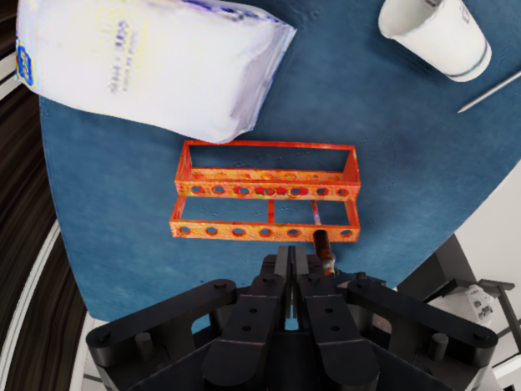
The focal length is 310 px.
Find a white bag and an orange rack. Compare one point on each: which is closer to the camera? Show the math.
White bag: at (88, 53), depth ≈ 17.3 cm
Orange rack: at (280, 176), depth ≈ 34.6 cm
Comparison: 17.3 < 34.6
Answer: white bag
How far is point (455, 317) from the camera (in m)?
0.085
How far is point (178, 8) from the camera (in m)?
0.168
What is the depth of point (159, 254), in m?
0.438
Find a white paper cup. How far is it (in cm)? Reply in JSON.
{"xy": [438, 19], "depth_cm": 17.0}
